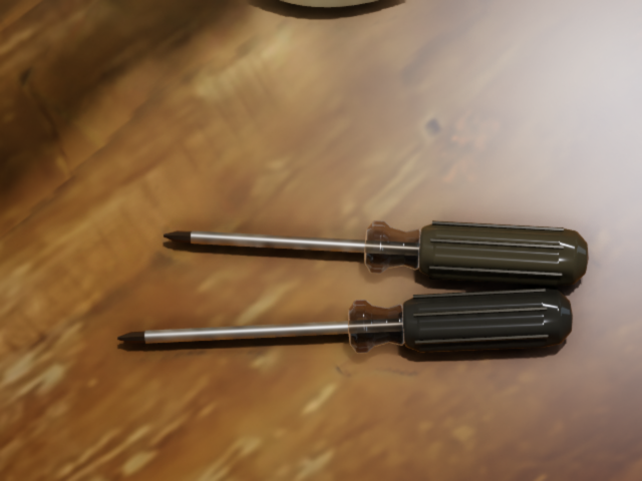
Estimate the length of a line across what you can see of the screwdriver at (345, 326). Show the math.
Physical size ≈ 20.8 cm
Opposite edges: (117, 337), (572, 316)
Size in the image = √((572 − 117)² + (337 − 316)²) = 455 px
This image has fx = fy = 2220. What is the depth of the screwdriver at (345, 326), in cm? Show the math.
Depth = focal length × physical size ÷ size in the image = 2220 × 20.8 ÷ 455 = 101.5 cm
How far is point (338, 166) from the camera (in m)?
1.039
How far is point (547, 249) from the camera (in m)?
1.003
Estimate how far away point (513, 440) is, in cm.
101.4
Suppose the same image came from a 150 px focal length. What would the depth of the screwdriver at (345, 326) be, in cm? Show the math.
Depth = focal length × physical size ÷ size in the image = 150 × 20.8 ÷ 455 = 6.9 cm
